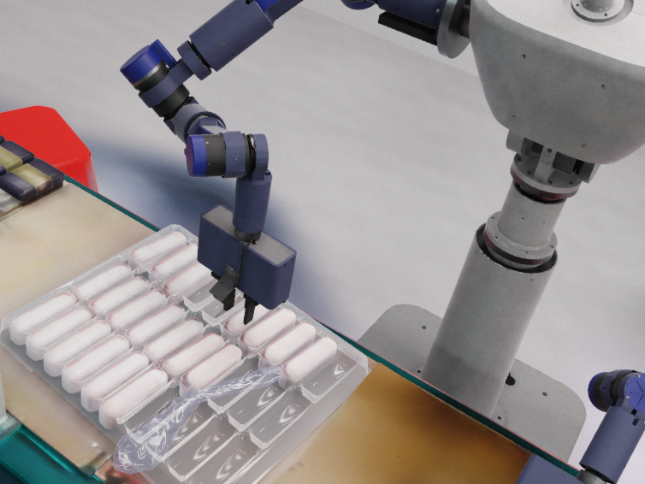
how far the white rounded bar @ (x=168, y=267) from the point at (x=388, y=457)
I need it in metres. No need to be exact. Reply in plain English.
I get 0.46 metres.
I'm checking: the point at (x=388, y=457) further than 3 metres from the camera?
no
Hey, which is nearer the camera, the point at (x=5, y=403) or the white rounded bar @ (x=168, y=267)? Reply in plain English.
The point at (x=5, y=403) sits closer.
